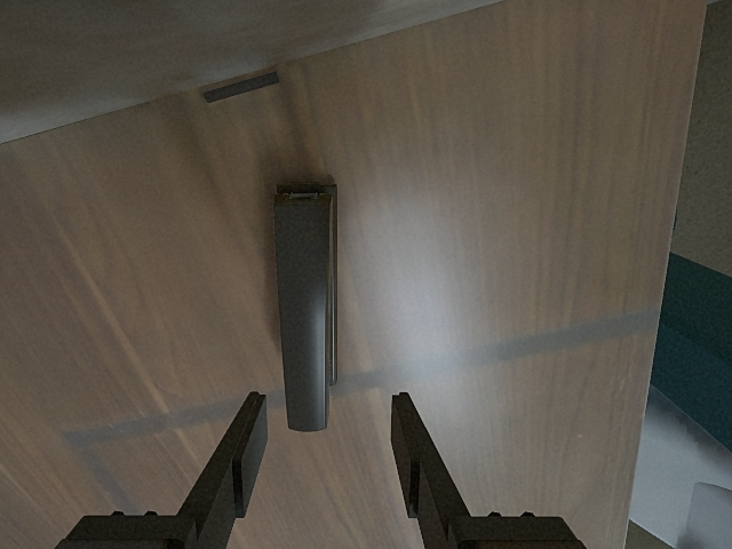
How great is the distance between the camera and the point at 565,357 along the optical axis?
0.290 metres

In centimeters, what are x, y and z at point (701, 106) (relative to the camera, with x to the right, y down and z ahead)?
(92.9, -46.8, 107.7)

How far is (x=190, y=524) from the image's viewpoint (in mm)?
79

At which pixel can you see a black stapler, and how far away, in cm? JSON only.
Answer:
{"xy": [303, 359], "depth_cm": 20.5}

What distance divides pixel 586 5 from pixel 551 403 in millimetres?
275

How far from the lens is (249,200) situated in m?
0.219

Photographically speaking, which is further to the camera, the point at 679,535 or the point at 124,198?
the point at 679,535

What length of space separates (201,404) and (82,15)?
276 mm

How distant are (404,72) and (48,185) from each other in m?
0.224

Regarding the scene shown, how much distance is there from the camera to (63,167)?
0.200 meters

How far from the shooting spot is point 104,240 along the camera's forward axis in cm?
22.1

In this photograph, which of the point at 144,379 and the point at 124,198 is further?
the point at 144,379

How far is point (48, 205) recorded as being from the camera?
8.20 inches

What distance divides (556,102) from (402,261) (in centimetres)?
12.7

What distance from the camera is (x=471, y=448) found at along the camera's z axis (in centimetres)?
32.6

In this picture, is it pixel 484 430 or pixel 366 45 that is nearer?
pixel 366 45

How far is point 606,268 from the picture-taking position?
0.854ft

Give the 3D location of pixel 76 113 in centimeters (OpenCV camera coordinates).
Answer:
(-14.9, -8.2, 17.0)
